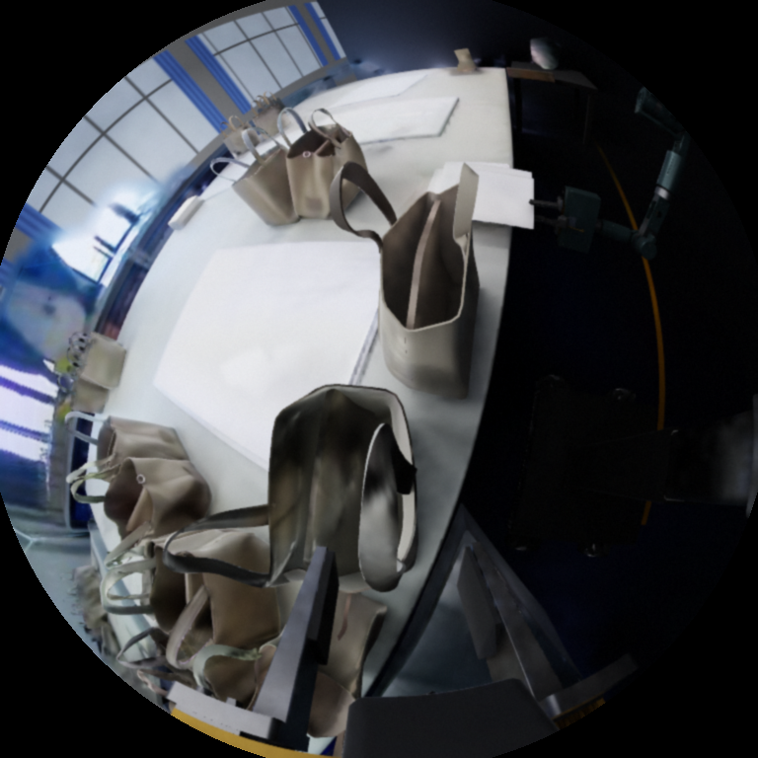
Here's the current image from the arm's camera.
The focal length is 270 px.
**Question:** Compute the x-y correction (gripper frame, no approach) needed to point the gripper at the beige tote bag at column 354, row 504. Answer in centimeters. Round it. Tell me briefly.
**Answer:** It's 4 centimeters left and 15 centimeters down.

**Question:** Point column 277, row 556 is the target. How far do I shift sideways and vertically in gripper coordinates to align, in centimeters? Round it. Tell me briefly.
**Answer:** Shift 12 centimeters left and 14 centimeters down.

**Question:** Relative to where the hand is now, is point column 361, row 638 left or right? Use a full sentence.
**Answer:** In this image, point column 361, row 638 sits on the gripper's left.

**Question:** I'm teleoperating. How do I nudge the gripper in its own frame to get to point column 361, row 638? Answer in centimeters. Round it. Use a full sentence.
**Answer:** Move the gripper 4 centimeters left, 36 centimeters down and 15 centimeters forward.

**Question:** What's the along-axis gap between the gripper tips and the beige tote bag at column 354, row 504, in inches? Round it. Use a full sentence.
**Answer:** The beige tote bag at column 354, row 504 lies ahead of the gripper tips, along the gripper axis, by 11 inches.

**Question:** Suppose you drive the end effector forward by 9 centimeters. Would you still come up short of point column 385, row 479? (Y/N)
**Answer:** N

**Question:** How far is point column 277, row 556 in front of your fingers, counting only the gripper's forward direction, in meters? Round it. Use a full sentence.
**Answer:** The approach depth from the fingertips to point column 277, row 556 is about 0.13 meters.

